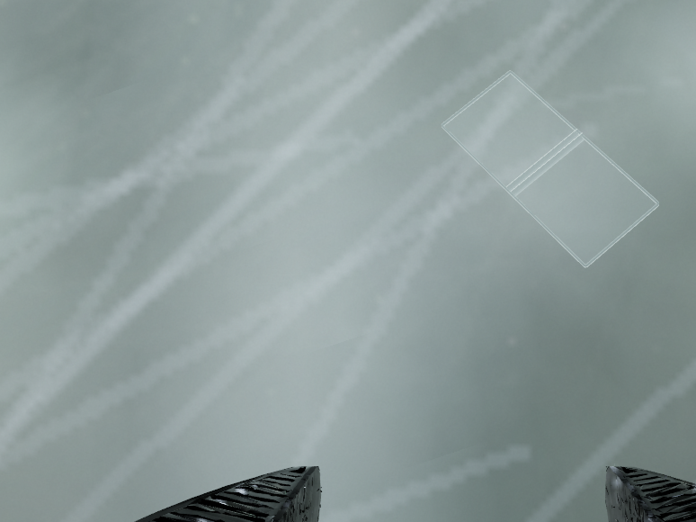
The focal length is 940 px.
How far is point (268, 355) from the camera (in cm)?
44.2
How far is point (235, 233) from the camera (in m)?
0.480
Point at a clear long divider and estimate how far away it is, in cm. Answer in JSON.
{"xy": [550, 188], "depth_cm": 45.4}
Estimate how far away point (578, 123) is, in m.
0.474
